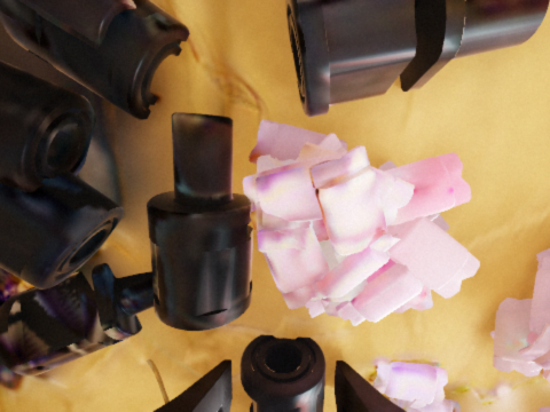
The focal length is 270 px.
> Work out how far pixel (x=521, y=193) is from the camera's viewpoint. Tell me briefly.
Close to 79 millimeters.
> Estimate the camera's range to the black stepped cylinder at (x=210, y=214). Tell me briefly.
Approximately 61 millimeters.
> What's the camera depth reading for pixel (x=545, y=103)? Tell me briefly.
Estimated at 72 millimeters.
> Depth comparison between pixel (x=548, y=293) and pixel (x=39, y=378): which is farther? Answer in a sentence.
The more distant is pixel (x=39, y=378).
> how far away is pixel (x=460, y=77) from the camera in this shot
Answer in a sentence.
It's about 71 millimeters away.
> Guess how far pixel (x=229, y=330) is from the lens. Tell me briefly.
About 97 millimeters.
